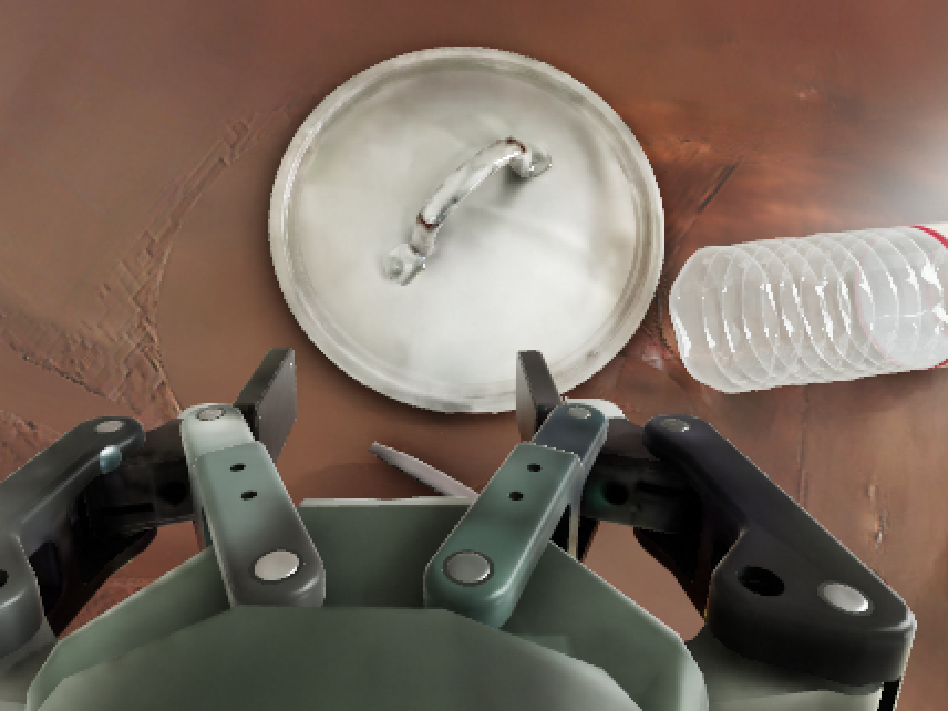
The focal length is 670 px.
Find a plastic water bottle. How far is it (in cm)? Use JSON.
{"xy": [778, 286], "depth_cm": 26.0}
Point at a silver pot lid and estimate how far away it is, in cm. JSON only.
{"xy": [379, 233], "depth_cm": 31.8}
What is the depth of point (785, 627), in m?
0.08
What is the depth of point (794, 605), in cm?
8.6
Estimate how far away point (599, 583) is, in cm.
9.5
